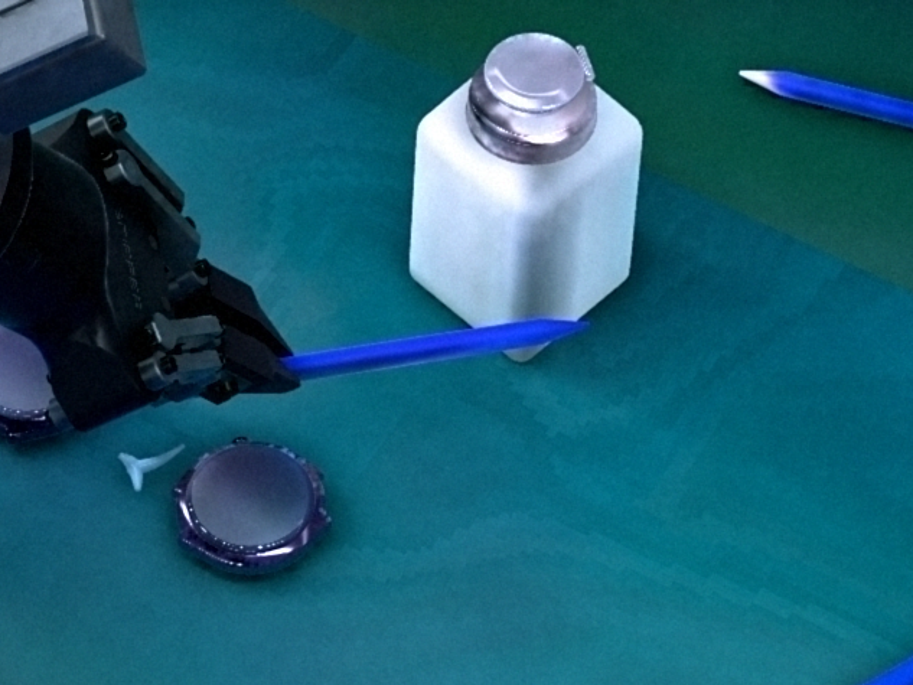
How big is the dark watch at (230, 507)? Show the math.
Real size ≈ 4.8 cm
Edges: (176, 516), (324, 494)
Apparent size = √((324 - 176)² + (516 - 494)²) = 150 px
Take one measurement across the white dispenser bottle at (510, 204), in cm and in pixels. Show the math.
Real size ≈ 7.2 cm
Edges: (412, 199), (634, 212)
Apparent size = √((634 - 412)² + (212 - 199)²) = 222 px
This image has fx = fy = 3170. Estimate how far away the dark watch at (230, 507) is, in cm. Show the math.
Distance = focal length · real size / apparent size = 3170 · 4.8 / 150 = 101.4 cm
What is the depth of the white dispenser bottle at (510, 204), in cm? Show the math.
Distance = focal length · real size / apparent size = 3170 · 7.2 / 222 = 102.8 cm
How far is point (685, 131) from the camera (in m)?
1.101
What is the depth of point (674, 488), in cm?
102.5
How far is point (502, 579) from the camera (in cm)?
100.9
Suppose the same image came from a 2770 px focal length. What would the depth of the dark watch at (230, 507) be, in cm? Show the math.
Distance = focal length · real size / apparent size = 2770 · 4.8 / 150 = 88.6 cm
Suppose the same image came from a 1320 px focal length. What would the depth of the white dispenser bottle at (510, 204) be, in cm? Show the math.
Distance = focal length · real size / apparent size = 1320 · 7.2 / 222 = 42.8 cm
